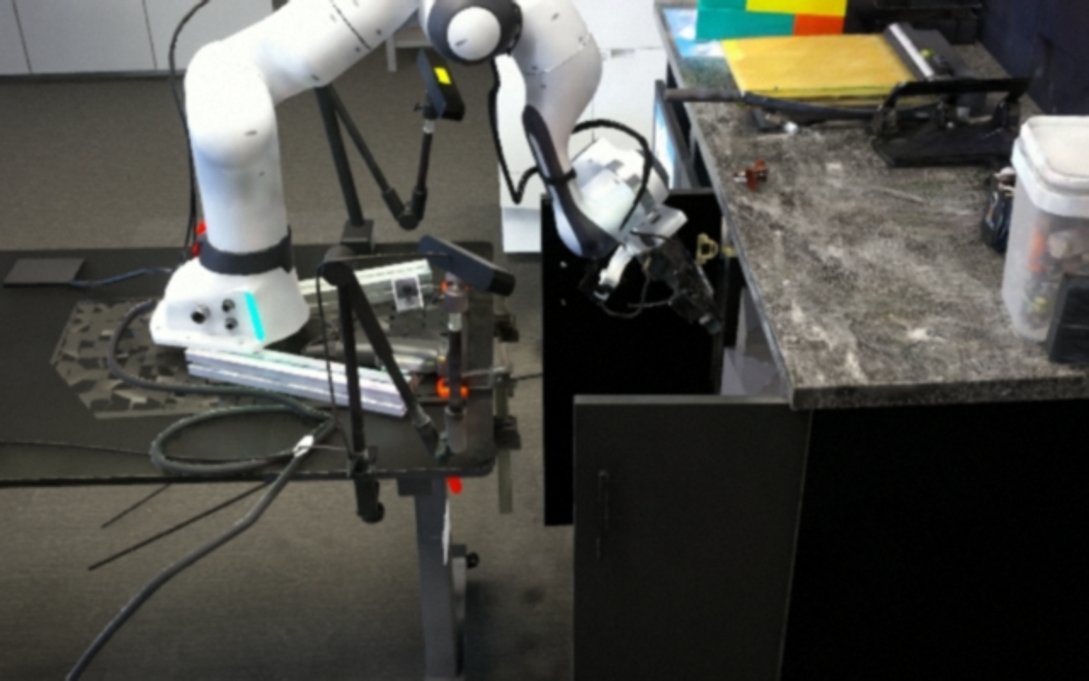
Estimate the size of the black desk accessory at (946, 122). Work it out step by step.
Physical size ≈ 25.8 cm
Opposite edges: (862, 125), (1019, 121)
Apparent size = √((1019 − 862)² + (125 − 121)²) = 157 px
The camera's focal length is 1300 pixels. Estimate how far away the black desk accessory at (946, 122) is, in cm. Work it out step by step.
Distance from the camera = focal length × physical size / apparent size = 1300 × 25.8 / 157 = 213.6 cm
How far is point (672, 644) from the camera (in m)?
1.94
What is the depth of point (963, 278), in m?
1.87
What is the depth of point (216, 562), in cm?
265.0
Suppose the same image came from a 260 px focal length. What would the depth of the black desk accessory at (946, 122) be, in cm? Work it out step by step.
Distance from the camera = focal length × physical size / apparent size = 260 × 25.8 / 157 = 42.7 cm
